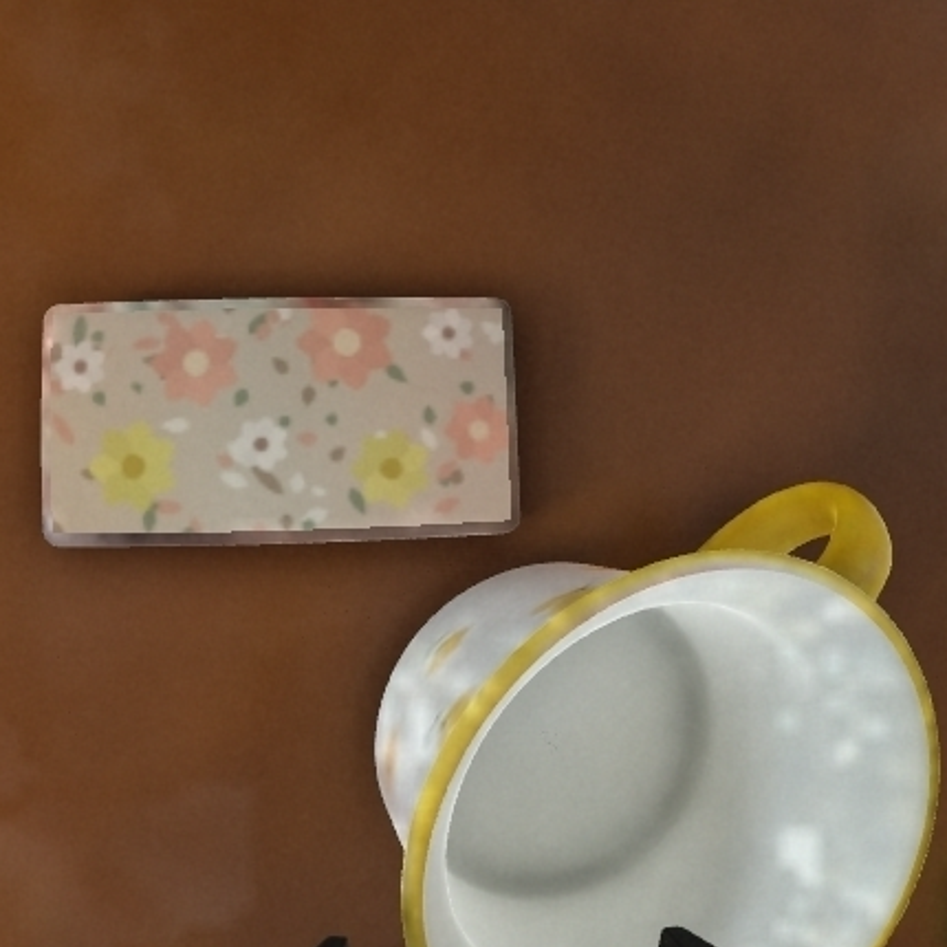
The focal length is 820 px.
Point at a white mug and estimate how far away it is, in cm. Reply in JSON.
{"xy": [730, 771], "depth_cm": 18.6}
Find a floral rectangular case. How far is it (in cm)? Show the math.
Position in the image: (159, 432)
Edges: (41, 426), (515, 415)
Span in the image = √((515 − 41)² + (426 − 415)²) = 474 px
Real span ≈ 10.5 cm
Distance = focal length × real span ÷ span in the image = 820 × 10.5 ÷ 474 = 18.2 cm
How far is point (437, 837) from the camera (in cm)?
11.4
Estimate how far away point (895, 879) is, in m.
0.128
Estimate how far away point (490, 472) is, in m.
0.183
